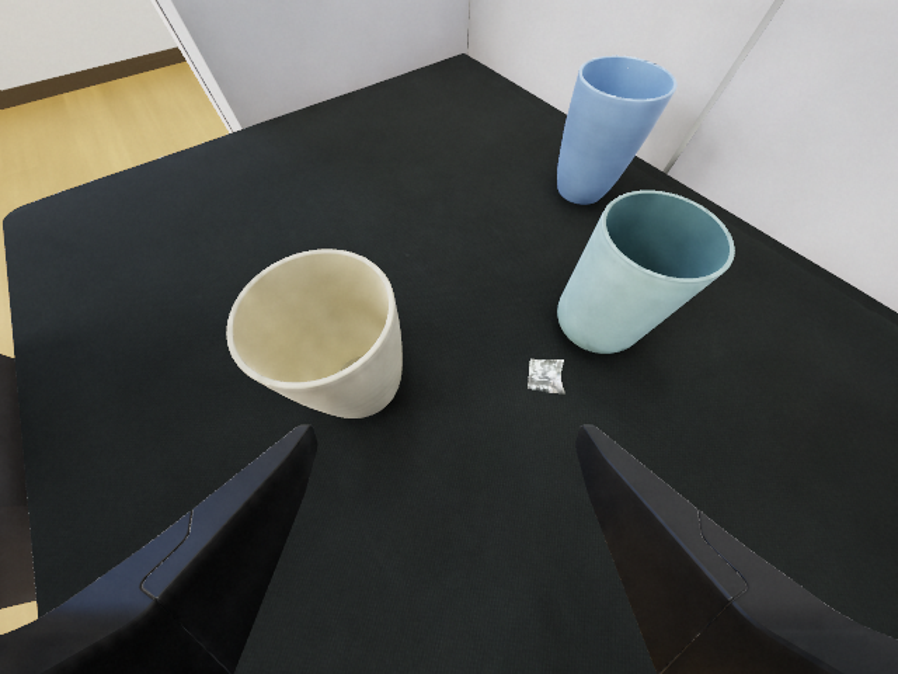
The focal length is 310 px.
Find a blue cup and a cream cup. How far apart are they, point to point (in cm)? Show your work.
Blue cup: pixel (641, 86), depth: about 28.2 cm
Cream cup: pixel (351, 346), depth: about 24.0 cm
Offset in the image plane: about 34.3 cm
Depth offset = 28.2 - 24.0 = 4.2 cm
Distance = sqrt(offset in the image plane^2 + depth offset^2) = sqrt(34.3^2 + 4.2^2) = 34.6 cm
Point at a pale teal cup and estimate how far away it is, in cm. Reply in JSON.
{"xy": [654, 268], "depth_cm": 22.7}
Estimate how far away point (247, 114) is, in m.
0.41
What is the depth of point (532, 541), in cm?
19.5
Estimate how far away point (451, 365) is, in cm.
25.0
